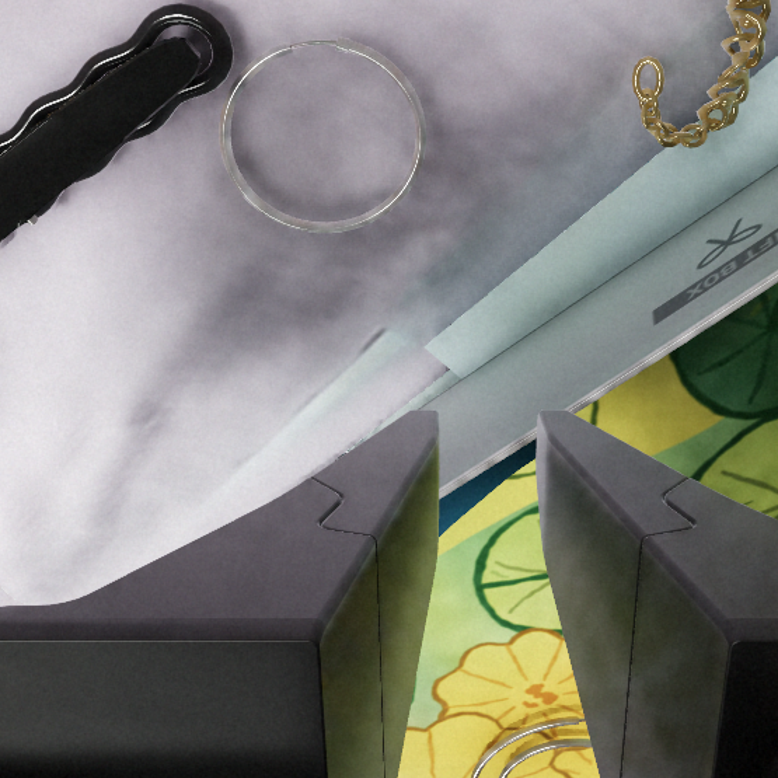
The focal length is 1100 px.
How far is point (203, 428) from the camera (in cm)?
21.4
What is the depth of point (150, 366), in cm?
19.6
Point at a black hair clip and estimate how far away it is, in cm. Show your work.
Pixel: (114, 110)
Edge pixels: (39, 98), (96, 174)
Apparent span = √((96 − 39)² + (174 − 98)²) = 95 px
True span ≈ 1.5 cm
Depth = focal length × true span ÷ apparent span = 1100 × 1.5 ÷ 95 = 17.4 cm
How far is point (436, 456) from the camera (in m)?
0.133
